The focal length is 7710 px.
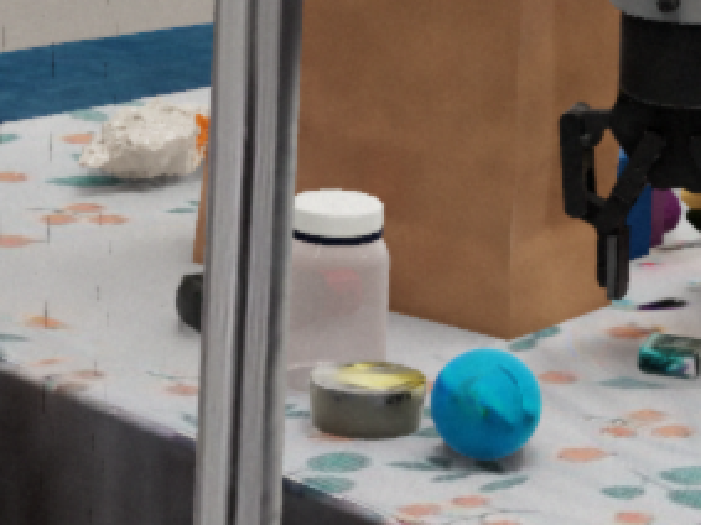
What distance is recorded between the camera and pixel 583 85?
14.026 ft

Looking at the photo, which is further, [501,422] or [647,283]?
[647,283]

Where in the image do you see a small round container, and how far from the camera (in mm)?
(333, 387), 4073 mm

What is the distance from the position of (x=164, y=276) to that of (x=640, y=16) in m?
0.37

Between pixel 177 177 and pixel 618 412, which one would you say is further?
pixel 177 177

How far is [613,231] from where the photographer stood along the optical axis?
4.20 m

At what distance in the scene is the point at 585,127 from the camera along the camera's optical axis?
4189 mm

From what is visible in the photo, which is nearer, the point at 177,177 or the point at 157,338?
the point at 157,338

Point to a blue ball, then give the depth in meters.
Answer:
(499,417), 4.017 meters

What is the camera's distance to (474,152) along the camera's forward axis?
4.24 m

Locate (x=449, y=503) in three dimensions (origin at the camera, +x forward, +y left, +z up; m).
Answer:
(3.972, -0.051, -0.124)

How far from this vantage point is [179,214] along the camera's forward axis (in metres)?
4.48

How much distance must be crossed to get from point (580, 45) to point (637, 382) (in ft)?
0.67

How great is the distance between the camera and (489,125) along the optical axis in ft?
13.87

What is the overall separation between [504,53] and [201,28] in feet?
2.33

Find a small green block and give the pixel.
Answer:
(662, 362)

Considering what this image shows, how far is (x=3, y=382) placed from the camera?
13.715ft

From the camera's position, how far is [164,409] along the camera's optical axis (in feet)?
13.49

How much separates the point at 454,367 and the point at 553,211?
27.4 cm

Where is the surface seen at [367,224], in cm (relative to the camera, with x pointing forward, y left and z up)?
(412.8, -0.9, 2.1)
